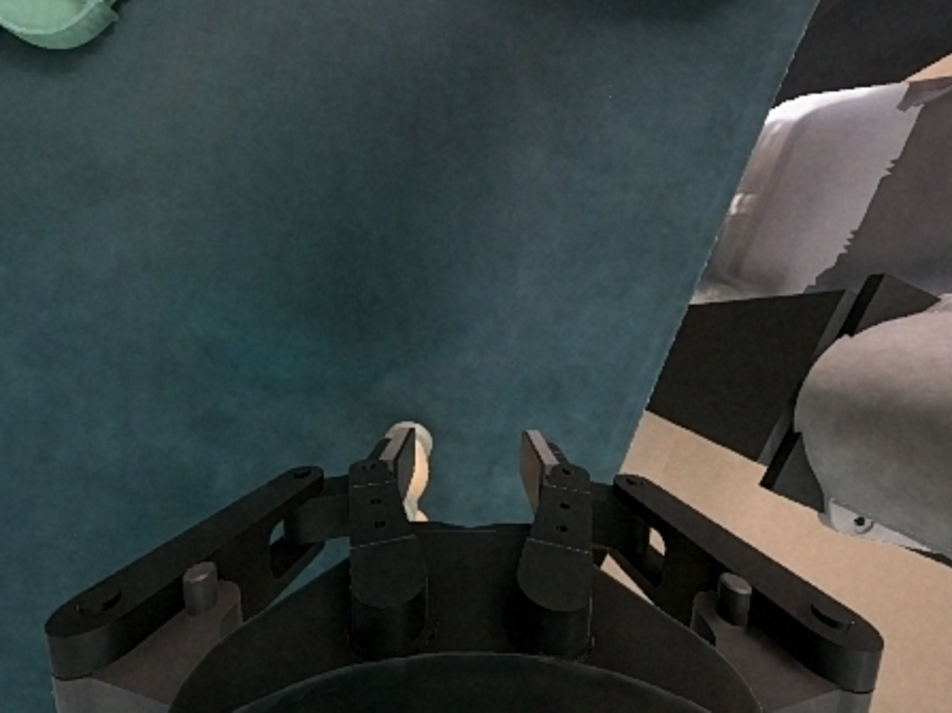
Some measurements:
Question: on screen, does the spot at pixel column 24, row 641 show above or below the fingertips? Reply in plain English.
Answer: The spot at pixel column 24, row 641 appears below the fingertips in the photo.

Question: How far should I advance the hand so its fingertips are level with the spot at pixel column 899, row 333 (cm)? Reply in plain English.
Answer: The approach depth from the fingertips to the spot at pixel column 899, row 333 is about 7.9 cm.

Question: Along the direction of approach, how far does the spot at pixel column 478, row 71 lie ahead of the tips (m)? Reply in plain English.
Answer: In the pointing direction, the distance still to close between the jaws and the spot at pixel column 478, row 71 is 0.108 m.

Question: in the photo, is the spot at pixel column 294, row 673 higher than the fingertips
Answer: No.

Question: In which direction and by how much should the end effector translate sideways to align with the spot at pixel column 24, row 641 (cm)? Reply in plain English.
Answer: Lining my fingers up with the spot at pixel column 24, row 641 takes a sideways move of 34.1 cm left.

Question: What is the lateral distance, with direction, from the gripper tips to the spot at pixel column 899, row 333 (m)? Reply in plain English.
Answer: The left/right displacement of the spot at pixel column 899, row 333 relative to the tool tip is 0.283 m right.

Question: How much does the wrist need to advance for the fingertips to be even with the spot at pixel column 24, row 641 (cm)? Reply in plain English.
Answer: The remaining forward travel before the fingers are even with the spot at pixel column 24, row 641 is 8.9 cm.

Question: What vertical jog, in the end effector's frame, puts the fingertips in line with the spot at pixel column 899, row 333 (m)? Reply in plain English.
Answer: For the arm to point straight at the spot at pixel column 899, row 333, its up/down shift in the end effector's frame is 0.048 m up.

